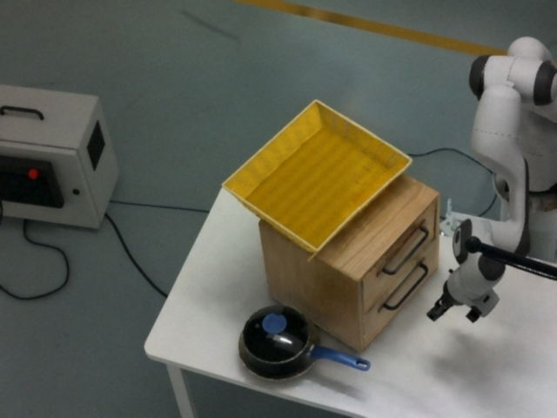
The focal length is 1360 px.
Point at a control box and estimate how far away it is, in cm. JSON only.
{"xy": [37, 153], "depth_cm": 446.6}
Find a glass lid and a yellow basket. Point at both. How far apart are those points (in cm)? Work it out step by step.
Glass lid: pixel (260, 331), depth ≈ 347.5 cm
Yellow basket: pixel (375, 176), depth ≈ 344.7 cm
Offset in the image plane ≈ 49.2 cm
Depth offset = 347.5 - 344.7 = 2.8 cm
Total distance = √(offset in the image plane² + depth offset²) = √(49.2² + 2.8²) = 49.3 cm
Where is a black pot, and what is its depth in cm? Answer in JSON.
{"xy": [331, 354], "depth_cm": 342.5}
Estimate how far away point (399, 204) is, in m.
3.403
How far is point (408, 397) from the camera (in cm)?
345.0
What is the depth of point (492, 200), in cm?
472.3
